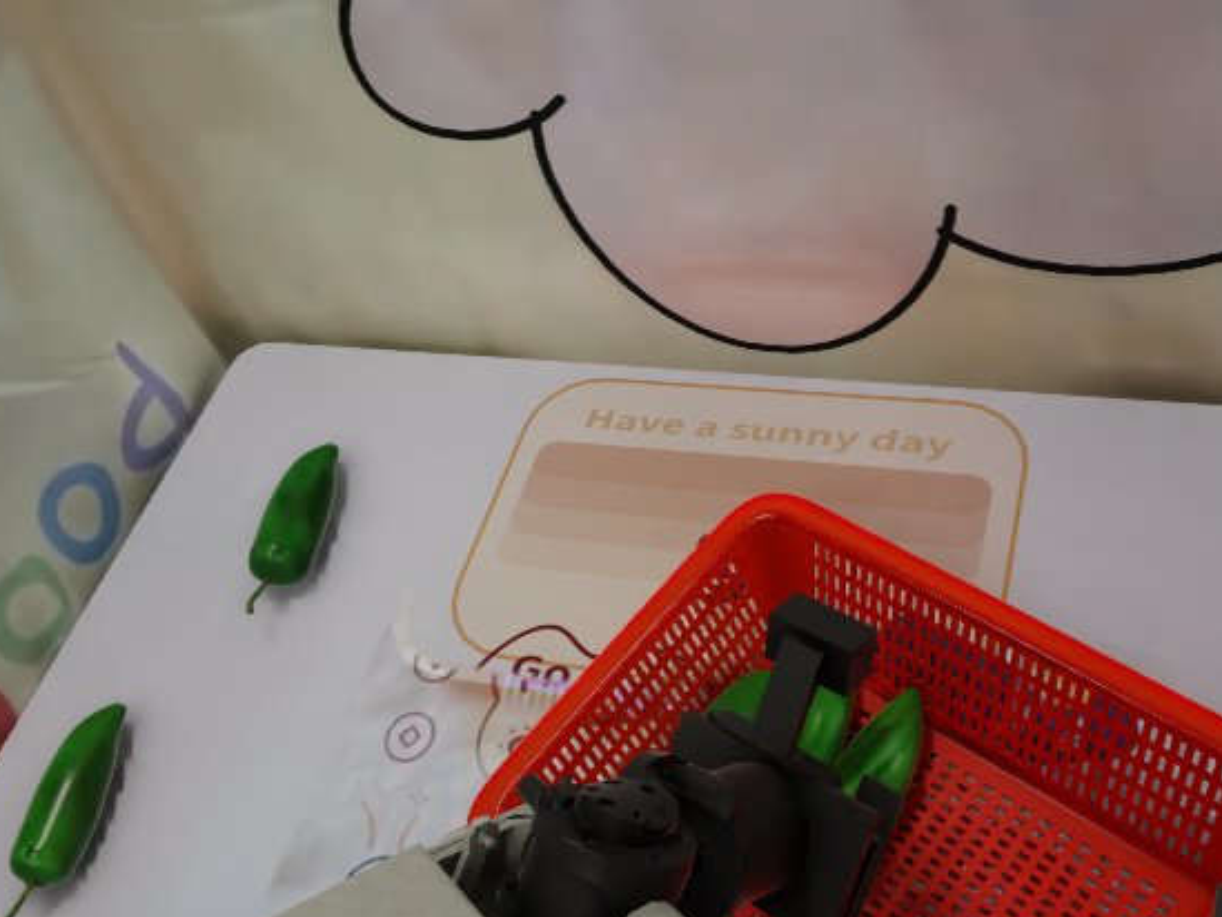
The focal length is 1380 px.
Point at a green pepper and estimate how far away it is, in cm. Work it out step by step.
Location: (63, 824)
Edge pixels: (29, 805), (93, 833)
Size in the image = sqrt((93 - 29)**2 + (833 - 805)**2) = 70 px
Real size ~ 4.1 cm
Distance = focal length * real size / size in the image = 1380 * 4.1 / 70 = 80.8 cm
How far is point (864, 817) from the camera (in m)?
0.59
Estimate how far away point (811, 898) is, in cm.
59.8
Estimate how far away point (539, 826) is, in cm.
49.6
